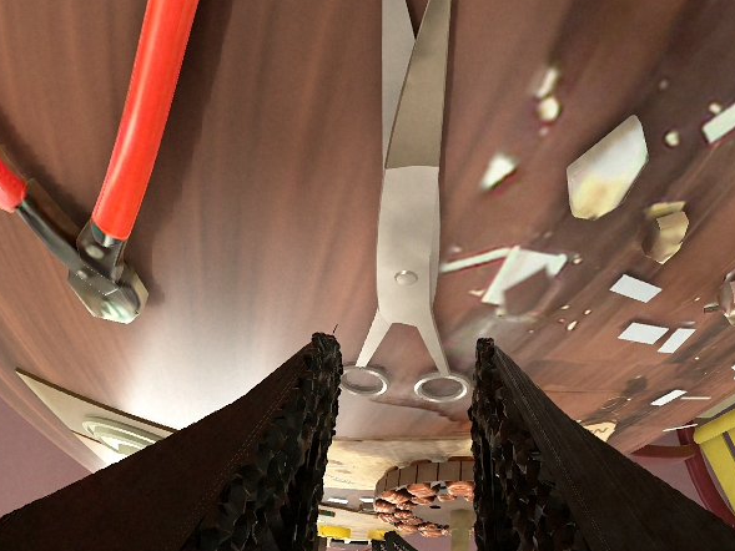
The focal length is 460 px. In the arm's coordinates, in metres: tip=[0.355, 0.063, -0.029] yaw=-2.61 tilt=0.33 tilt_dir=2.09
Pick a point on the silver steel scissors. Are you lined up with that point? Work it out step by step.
Silver steel scissors: at (413, 158)
Spot straight below the gripper: (413, 232)
Gap right in the picture ≈ -0.001 m
Gap up in the picture ≈ 0.025 m
Picture right, in the arm's axes = (cos(yaw), sin(yaw)) = (cos(-2.61), sin(-2.61)) = (-0.862, -0.507)
Picture up, in the arm's axes = (-sin(yaw), cos(yaw)) = (0.507, -0.862)
Move = gap right · picture right + gap up · picture up = -0.001 · (-0.862, -0.507) + 0.025 · (0.507, -0.862) = (0.014, -0.021) m
Goal = tip + move = (0.355, 0.063) + (0.014, -0.021) = (0.369, 0.042) m
Length of the move = √(0.014² + (-0.021)²) = 0.025 m
Lined up (within 0.02 m)? 0.025 ≥ 0.02, so no
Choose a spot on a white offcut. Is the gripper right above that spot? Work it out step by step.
White offcut: at (645, 292)
Spot straight below the gripper: (413, 232)
Gap right in the picture ≈ 0.082 m
Gap up in the picture ≈ -0.026 m
Picture right, in the arm's axes = (cos(yaw), sin(yaw)) = (cos(-2.61), sin(-2.61)) = (-0.862, -0.507)
Picture up, in the arm's axes = (-sin(yaw), cos(yaw)) = (0.507, -0.862)
Move = gap right · picture right + gap up · picture up = 0.082 · (-0.862, -0.507) + (-0.026) · (0.507, -0.862) = (-0.084, -0.019) m
Goal = tip + move = (0.355, 0.063) + (-0.084, -0.019) = (0.271, 0.044) m
Length of the move = √((-0.084)² + (-0.019)²) = 0.086 m
Lined up (within 0.02 m)? 0.086 ≥ 0.02, so no
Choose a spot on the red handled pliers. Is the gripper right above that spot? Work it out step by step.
Red handled pliers: at (146, 94)
Spot straight below the gripper: (413, 232)
Gap right in the picture ≈ -0.058 m
Gap up in the picture ≈ 0.049 m
Picture right, in the arm's axes = (cos(yaw), sin(yaw)) = (cos(-2.61), sin(-2.61)) = (-0.862, -0.507)
Picture up, in the arm's axes = (-sin(yaw), cos(yaw)) = (0.507, -0.862)
Move = gap right · picture right + gap up · picture up = -0.058 · (-0.862, -0.507) + 0.049 · (0.507, -0.862) = (0.075, -0.013) m
Goal = tip + move = (0.355, 0.063) + (0.075, -0.013) = (0.430, 0.050) m
Length of the move = √(0.075² + (-0.013)²) = 0.076 m
Lined up (within 0.02 m)? 0.076 ≥ 0.02, so no
